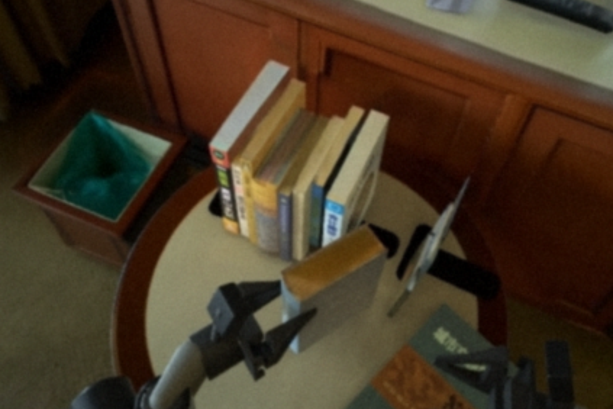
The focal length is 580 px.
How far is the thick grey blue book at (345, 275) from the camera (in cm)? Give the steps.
Real size ≈ 16.7 cm
Edge pixels: (282, 317), (388, 248)
Size in the image = √((388 - 282)² + (317 - 248)²) = 126 px
Depth = focal length × real size / size in the image = 580 × 16.7 / 126 = 76.9 cm
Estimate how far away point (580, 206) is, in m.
1.005
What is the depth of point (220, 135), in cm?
79.2
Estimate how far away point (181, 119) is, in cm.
131.8
